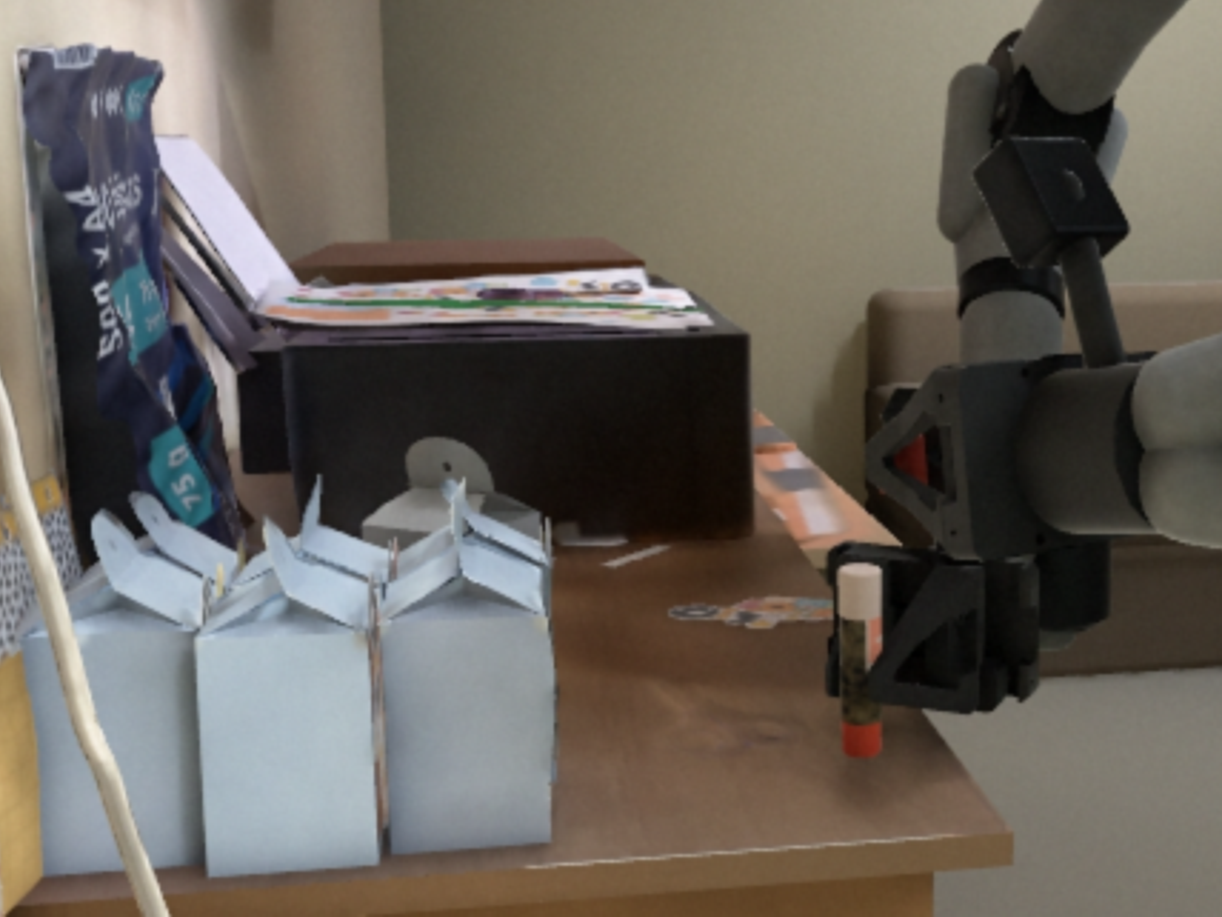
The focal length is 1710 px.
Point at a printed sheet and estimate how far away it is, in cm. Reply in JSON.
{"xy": [509, 315], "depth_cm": 121.4}
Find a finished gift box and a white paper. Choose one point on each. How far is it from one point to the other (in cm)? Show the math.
Finished gift box: pixel (258, 812), depth ≈ 64.2 cm
White paper: pixel (178, 161), depth ≈ 132.2 cm
Offset in the image plane ≈ 43.5 cm
Depth offset = 132.2 − 64.2 = 68.0 cm
Total distance = √(offset in the image plane² + depth offset²) = √(43.5² + 68.0²) = 80.7 cm
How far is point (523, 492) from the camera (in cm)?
118.9
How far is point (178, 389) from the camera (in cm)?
117.7
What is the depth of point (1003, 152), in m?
0.58
